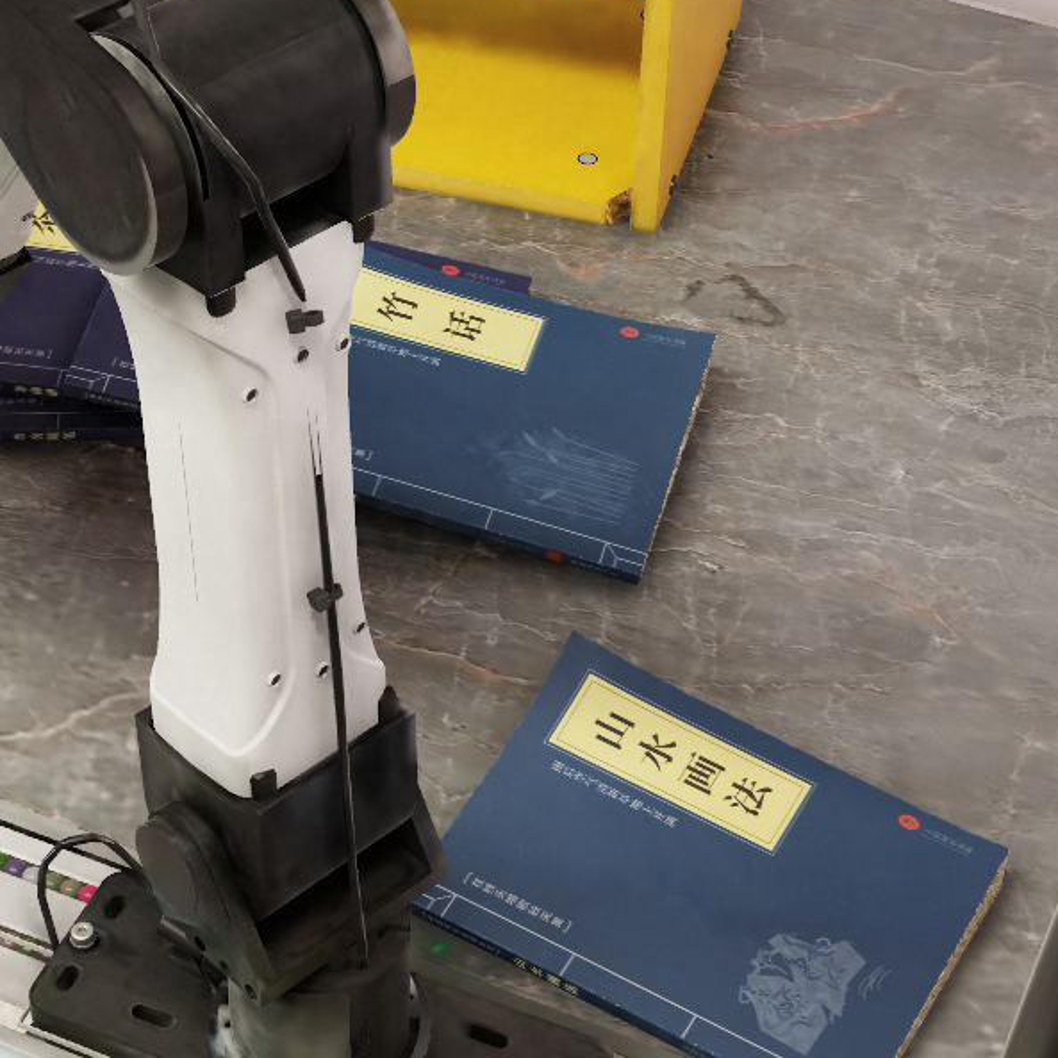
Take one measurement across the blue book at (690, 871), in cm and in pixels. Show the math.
Actual size ≈ 18.5 cm
Opposite edges: (488, 770), (936, 995)
Size in the image = √((936 − 488)² + (995 − 770)²) = 501 px
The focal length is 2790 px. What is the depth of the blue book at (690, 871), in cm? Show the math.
Depth = focal length × actual size ÷ size in the image = 2790 × 18.5 ÷ 501 = 103.0 cm
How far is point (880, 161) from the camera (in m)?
1.395
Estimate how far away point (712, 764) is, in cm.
105.2
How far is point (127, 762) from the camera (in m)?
1.078
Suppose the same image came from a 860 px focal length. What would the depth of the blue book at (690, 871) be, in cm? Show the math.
Depth = focal length × actual size ÷ size in the image = 860 × 18.5 ÷ 501 = 31.8 cm
